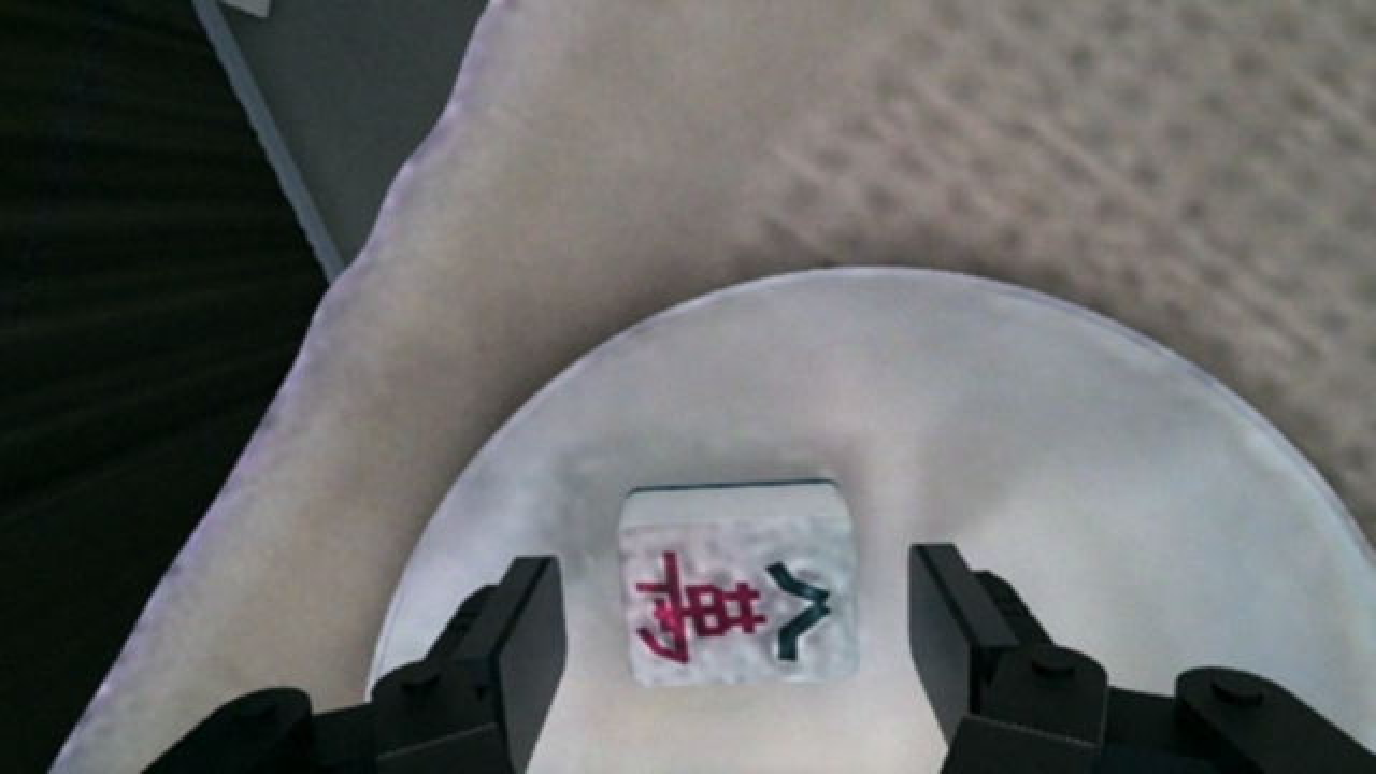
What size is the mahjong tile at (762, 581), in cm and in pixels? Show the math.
Real size ~ 4.2 cm
Endpoints: (621, 588), (855, 578)
Size in the image = sqrt((855 - 621)**2 + (588 - 578)**2) = 234 px
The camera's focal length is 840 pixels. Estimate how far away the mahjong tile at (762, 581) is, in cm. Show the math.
Distance = focal length * real size / size in the image = 840 * 4.2 / 234 = 15.1 cm
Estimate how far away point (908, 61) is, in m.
0.153
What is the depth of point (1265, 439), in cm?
14.7
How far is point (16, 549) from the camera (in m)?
0.418
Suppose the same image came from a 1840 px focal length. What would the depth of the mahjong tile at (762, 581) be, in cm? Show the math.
Distance = focal length * real size / size in the image = 1840 * 4.2 / 234 = 33.0 cm
